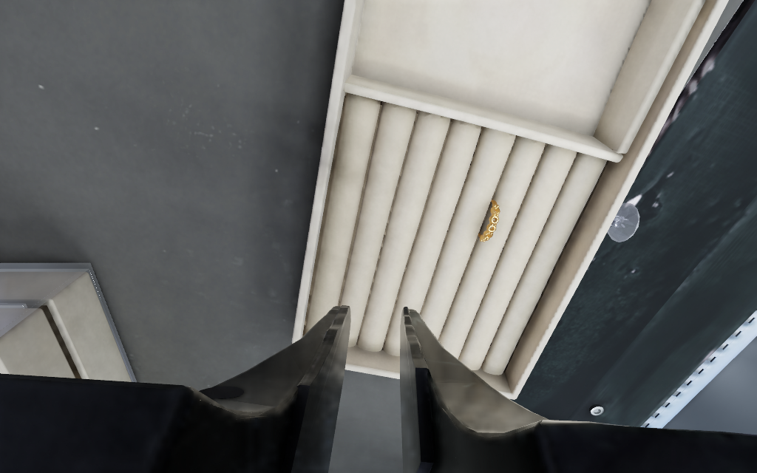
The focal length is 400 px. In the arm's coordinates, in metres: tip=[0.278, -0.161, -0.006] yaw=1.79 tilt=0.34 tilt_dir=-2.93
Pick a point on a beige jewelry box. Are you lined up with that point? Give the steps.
Beige jewelry box: pixel (31, 288)
Where the gripper would land: (378, 221)
Offset right in the image: about -0.178 m
Offset up in the image: about -0.044 m
Image right, in the arm's axes = (cos(yaw), sin(yaw)) = (cos(1.79), sin(1.79)) = (-0.217, 0.976)
Image up, in the arm's axes = (-sin(yaw), cos(yaw)) = (-0.976, -0.217)
Move = offset right * image right + offset up * image up = -0.178 * (-0.217, 0.976) + (-0.044) * (-0.976, -0.217) = (0.082, -0.164) m
New position = tip + move = (0.278, -0.161) + (0.082, -0.164) = (0.360, -0.325) m
Distance to move = sqrt(0.082^2 + (-0.164)^2) = 0.183 m
Lined up (within 0.02 m)? 0.183 >= 0.02, so no
